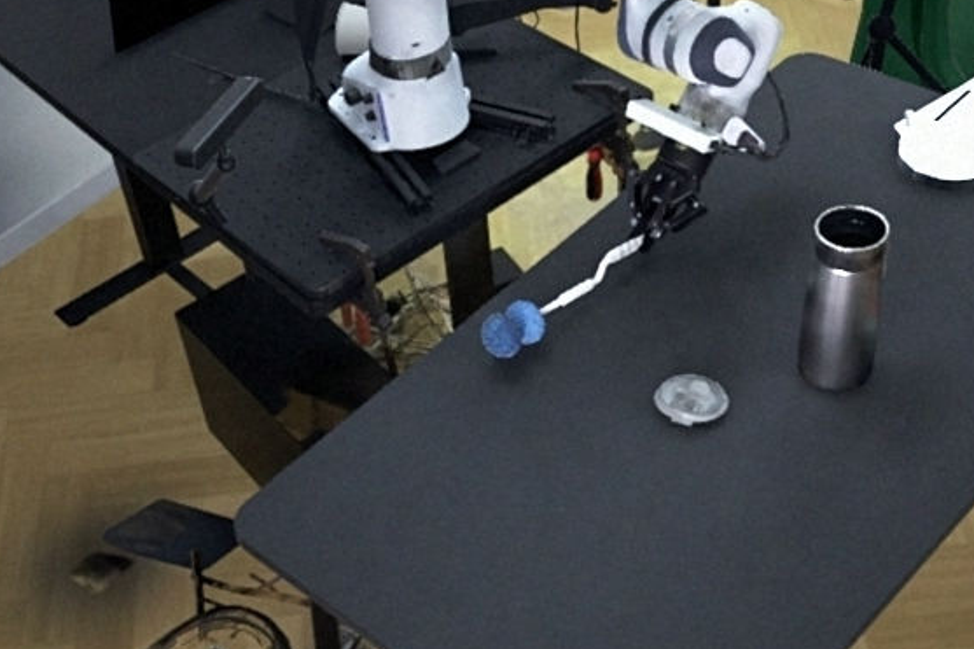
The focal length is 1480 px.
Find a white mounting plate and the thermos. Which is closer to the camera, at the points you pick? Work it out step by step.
White mounting plate: at (953, 132), depth: about 216.5 cm
Thermos: at (822, 343), depth: about 182.6 cm
Compare the depths: 182.6 < 216.5
Closer to the camera: thermos
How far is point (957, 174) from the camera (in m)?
2.099
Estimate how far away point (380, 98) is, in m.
2.100
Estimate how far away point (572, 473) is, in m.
1.846
